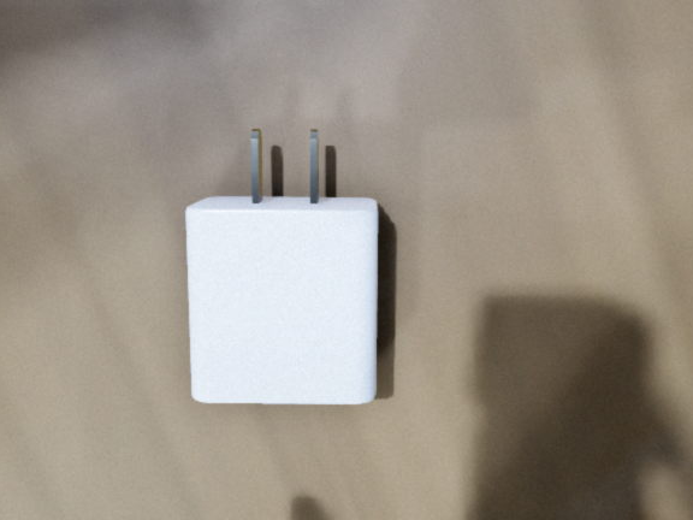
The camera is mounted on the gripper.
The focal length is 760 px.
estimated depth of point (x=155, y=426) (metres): 0.193
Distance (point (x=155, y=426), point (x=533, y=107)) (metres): 0.122
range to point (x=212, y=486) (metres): 0.196
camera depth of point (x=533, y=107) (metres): 0.177
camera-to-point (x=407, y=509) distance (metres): 0.196
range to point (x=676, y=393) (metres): 0.188
